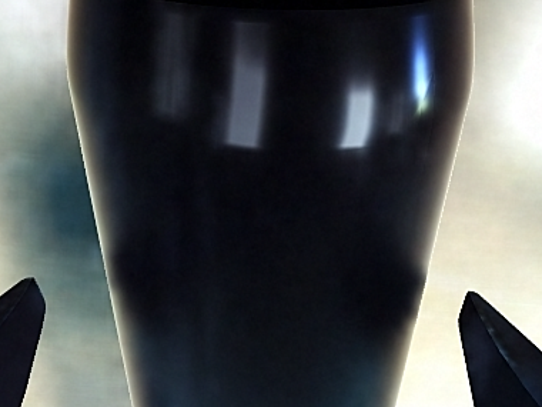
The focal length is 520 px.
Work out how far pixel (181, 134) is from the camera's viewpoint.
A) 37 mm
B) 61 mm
B
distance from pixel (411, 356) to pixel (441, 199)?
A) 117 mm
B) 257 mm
A
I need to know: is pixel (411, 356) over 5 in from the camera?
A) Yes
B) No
A
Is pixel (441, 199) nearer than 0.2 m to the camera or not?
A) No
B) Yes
B
